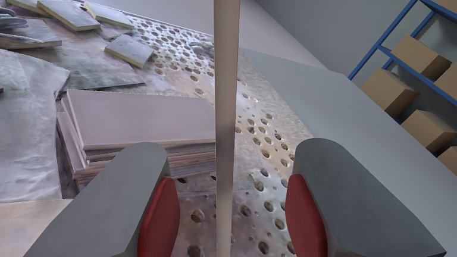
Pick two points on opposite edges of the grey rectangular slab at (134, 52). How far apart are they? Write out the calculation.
True size ≈ 10.2 cm
Opposite edges: (112, 41), (148, 59)
Apparent size = √((148 − 112)² + (59 − 41)²) = 40 px
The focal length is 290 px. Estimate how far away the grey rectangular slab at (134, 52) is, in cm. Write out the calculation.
Distance = focal length × true size ÷ apparent size = 290 × 10.2 ÷ 40 = 74.0 cm
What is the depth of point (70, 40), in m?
0.70
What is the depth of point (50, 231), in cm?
8.2
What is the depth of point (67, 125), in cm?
44.6
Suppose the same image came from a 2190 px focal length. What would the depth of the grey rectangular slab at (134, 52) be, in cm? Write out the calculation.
Distance = focal length × true size ÷ apparent size = 2190 × 10.2 ÷ 40 = 558.5 cm
